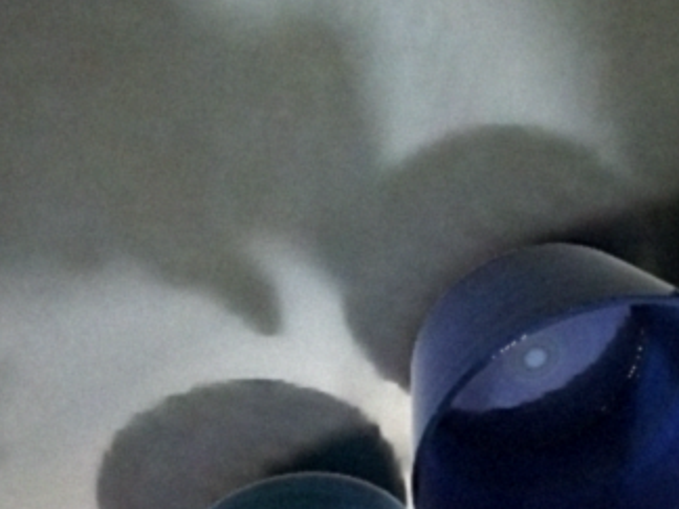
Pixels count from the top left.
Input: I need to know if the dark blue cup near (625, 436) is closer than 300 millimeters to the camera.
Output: Yes
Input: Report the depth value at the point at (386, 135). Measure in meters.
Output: 0.117 meters
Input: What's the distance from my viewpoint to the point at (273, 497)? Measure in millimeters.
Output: 150 millimeters
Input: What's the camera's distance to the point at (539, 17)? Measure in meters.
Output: 0.099 meters
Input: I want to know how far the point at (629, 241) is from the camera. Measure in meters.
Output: 0.123 meters
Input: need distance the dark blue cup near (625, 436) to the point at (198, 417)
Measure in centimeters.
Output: 16.8 centimeters
